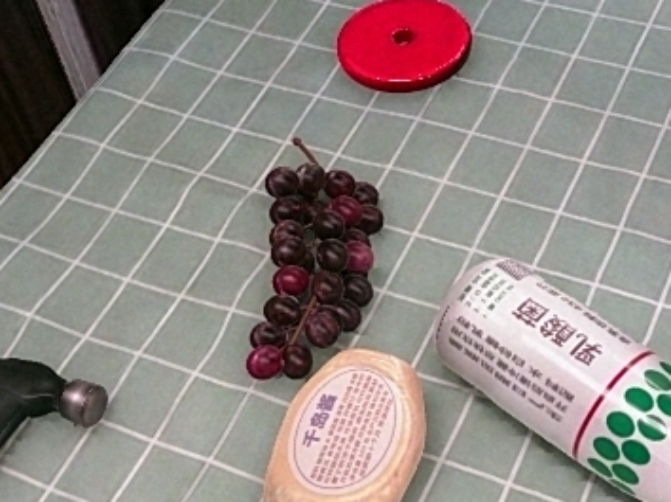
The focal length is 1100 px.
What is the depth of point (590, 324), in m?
0.549
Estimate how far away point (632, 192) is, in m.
0.687
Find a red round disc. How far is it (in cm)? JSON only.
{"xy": [410, 40], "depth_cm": 78.7}
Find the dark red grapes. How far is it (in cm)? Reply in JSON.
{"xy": [330, 220], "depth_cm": 64.2}
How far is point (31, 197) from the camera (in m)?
0.733
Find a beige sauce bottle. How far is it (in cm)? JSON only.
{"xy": [330, 484], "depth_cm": 53.5}
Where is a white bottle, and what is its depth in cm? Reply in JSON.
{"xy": [516, 309], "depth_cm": 55.7}
